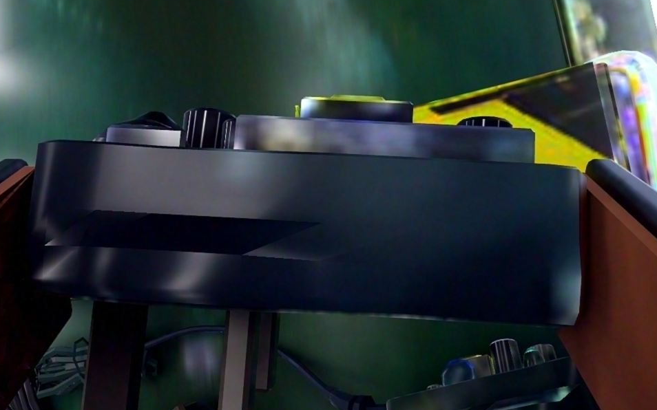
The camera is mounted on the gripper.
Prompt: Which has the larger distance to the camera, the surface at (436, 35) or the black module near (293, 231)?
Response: The surface at (436, 35).

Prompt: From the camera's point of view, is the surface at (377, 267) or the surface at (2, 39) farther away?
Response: The surface at (2, 39).

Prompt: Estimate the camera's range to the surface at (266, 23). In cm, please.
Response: Roughly 30.3 cm.

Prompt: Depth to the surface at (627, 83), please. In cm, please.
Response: Roughly 21.3 cm.

